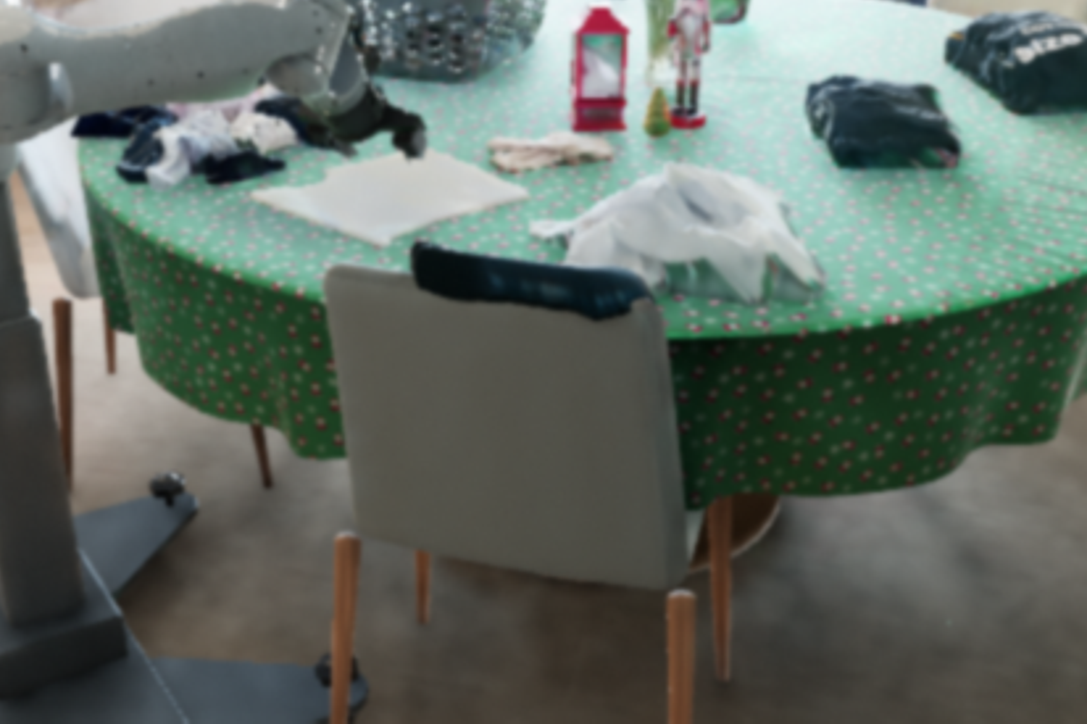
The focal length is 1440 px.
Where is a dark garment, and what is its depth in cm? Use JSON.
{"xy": [451, 283], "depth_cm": 155.2}
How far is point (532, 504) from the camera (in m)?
1.75
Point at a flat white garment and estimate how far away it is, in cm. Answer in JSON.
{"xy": [343, 201], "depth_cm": 202.7}
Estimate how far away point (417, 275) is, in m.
1.57
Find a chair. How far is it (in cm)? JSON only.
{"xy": [527, 459], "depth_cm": 170.2}
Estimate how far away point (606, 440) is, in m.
1.65
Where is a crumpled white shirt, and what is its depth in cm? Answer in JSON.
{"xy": [740, 246], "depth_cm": 169.8}
